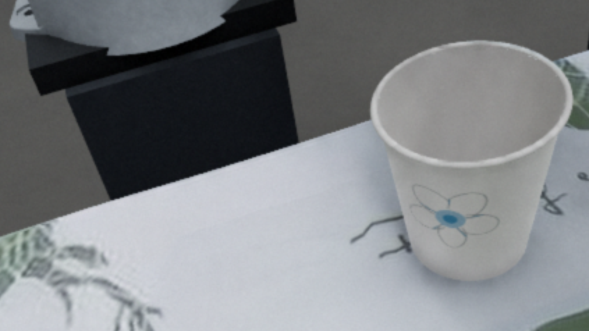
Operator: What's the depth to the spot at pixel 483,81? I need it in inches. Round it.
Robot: ~12 inches
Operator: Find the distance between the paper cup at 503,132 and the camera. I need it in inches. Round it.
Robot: ~13 inches
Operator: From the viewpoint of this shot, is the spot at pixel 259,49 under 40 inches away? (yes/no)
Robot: yes
